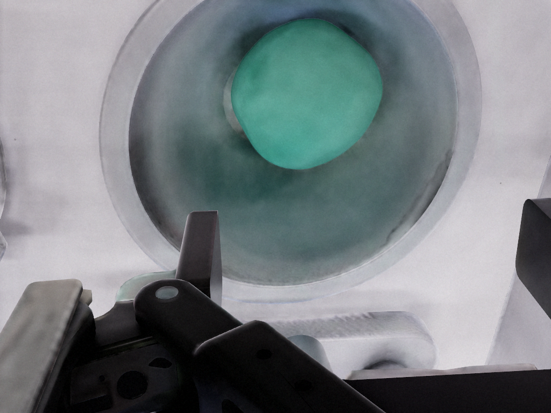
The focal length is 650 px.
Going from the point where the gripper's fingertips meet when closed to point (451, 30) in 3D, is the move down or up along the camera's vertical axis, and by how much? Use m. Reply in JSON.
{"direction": "up", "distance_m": 0.076}

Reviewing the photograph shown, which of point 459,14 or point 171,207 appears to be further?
point 171,207

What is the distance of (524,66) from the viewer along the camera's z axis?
0.920 feet

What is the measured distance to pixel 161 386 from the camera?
118mm

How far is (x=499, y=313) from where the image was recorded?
345 mm

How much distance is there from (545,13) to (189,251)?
0.208 m

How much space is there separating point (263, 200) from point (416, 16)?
12.1 cm

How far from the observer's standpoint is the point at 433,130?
1.000 feet

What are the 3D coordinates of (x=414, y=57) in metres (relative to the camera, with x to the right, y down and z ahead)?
(0.063, -0.068, 0.296)

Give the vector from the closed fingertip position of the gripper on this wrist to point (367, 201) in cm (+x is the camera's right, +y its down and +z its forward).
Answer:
(2.3, -0.7, 15.9)

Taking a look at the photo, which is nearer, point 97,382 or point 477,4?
point 97,382

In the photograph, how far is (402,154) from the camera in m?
0.323

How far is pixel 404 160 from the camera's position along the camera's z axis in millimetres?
322

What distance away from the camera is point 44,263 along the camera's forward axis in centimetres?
27.8

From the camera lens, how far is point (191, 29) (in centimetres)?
28.2

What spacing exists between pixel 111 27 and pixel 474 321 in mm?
234

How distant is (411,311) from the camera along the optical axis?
33.2 cm

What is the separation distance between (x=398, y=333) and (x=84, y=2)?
20.3cm

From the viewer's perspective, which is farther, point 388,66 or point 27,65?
point 388,66

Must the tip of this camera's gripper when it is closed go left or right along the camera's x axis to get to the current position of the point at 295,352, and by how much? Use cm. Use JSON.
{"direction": "left", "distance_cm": 2.1}

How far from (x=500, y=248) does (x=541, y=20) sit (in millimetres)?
112

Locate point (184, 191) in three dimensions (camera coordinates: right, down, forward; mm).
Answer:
(-44, -7, 315)

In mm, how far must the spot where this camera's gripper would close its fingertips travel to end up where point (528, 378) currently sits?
80

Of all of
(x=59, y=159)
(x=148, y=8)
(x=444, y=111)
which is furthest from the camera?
(x=444, y=111)

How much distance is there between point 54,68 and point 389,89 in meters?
0.158

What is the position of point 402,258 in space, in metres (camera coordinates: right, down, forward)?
(0.061, 0.025, 0.313)

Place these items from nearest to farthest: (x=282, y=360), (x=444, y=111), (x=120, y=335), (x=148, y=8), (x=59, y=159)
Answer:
(x=282, y=360)
(x=120, y=335)
(x=148, y=8)
(x=59, y=159)
(x=444, y=111)
